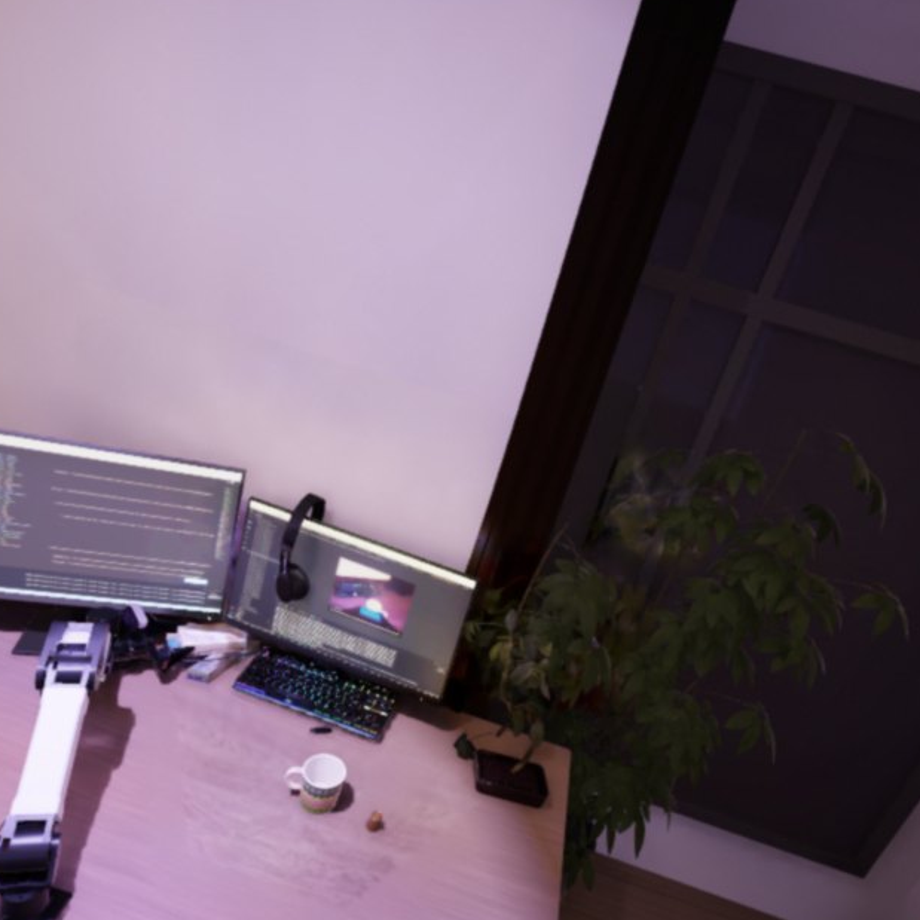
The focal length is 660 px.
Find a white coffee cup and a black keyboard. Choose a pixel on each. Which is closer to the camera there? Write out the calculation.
White coffee cup: at (326, 773), depth ~ 131.1 cm
Black keyboard: at (324, 687), depth ~ 151.7 cm
Compare the depths: 131.1 < 151.7
Closer to the camera: white coffee cup
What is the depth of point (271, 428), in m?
1.464
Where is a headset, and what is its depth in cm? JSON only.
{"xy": [289, 583], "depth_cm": 141.7}
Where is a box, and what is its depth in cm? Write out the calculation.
Position in the image: (223, 635)
Opposite edges: (180, 641), (243, 635)
Size in pixels = sqrt((243 - 180)**2 + (641 - 635)**2) = 63 px
Actual size ~ 13.9 cm
Distance from the camera = focal length * actual size / size in pixels = 660 * 13.9 / 63 = 145.6 cm
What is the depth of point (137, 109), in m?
1.277
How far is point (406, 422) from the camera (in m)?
1.401
